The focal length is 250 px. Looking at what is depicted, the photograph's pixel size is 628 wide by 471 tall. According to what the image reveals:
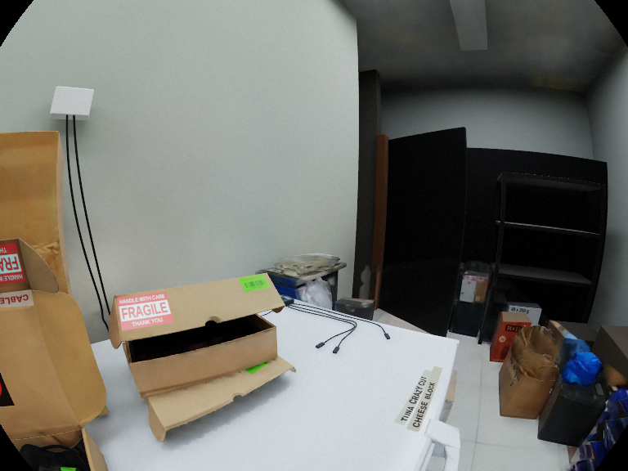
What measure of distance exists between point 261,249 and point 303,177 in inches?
17.99

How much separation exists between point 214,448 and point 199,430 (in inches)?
1.90

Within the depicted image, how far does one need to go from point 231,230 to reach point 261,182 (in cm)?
25.2

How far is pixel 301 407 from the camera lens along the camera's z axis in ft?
1.276

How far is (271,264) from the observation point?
1169mm

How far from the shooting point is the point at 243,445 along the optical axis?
0.287 metres

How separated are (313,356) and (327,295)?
487mm

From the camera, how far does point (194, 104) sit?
0.739 m

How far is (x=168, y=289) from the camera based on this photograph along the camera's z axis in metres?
0.319

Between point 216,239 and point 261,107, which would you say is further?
point 261,107

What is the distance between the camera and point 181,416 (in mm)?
263

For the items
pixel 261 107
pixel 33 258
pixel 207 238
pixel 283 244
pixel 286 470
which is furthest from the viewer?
pixel 283 244

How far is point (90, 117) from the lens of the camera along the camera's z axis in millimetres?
458

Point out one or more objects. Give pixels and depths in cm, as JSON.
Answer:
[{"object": "brown box", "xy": [189, 309], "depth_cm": 31.5}]

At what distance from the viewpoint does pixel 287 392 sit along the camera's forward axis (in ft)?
1.408

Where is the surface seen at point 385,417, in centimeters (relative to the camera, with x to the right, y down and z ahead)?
(12.8, 32.5, 35.7)

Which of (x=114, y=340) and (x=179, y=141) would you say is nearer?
(x=114, y=340)

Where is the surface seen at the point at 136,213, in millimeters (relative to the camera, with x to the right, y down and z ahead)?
(-540, -69, 638)
